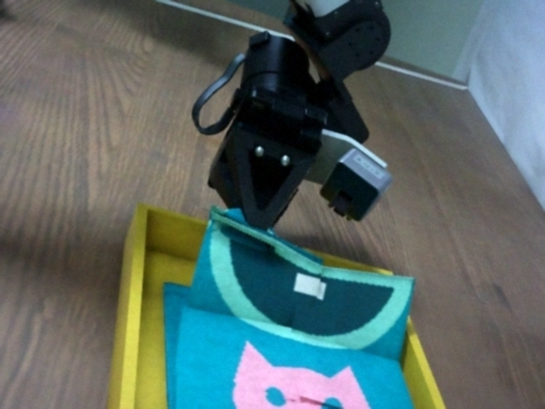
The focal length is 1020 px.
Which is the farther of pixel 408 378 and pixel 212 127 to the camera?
pixel 212 127

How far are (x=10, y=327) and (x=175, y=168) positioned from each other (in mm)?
368

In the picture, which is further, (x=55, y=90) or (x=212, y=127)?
(x=55, y=90)

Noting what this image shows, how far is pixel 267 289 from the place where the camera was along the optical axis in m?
0.729

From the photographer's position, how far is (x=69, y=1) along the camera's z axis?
1423 mm

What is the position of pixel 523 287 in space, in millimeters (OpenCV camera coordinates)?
(256, 85, 1040)

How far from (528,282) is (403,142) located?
354 mm

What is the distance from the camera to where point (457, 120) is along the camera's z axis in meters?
1.564

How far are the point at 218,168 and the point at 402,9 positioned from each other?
192.5 cm

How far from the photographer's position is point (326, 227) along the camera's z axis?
3.297 feet

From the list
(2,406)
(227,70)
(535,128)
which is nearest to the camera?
(2,406)

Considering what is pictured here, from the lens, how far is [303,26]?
34.60 inches

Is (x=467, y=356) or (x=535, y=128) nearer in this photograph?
(x=467, y=356)

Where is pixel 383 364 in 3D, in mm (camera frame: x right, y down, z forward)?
(80, 115, 734)

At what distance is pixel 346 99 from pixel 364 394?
11.32 inches

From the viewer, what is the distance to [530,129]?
1456 millimetres

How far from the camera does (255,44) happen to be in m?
0.860

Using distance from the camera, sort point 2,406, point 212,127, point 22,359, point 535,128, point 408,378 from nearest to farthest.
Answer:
point 2,406 → point 22,359 → point 408,378 → point 212,127 → point 535,128

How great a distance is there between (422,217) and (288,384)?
1.622 feet

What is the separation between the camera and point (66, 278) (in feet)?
2.463

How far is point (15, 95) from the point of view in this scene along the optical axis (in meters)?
1.040

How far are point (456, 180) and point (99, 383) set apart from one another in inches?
29.17

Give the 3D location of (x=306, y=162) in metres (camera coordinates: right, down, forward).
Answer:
(0.026, -0.032, 0.775)
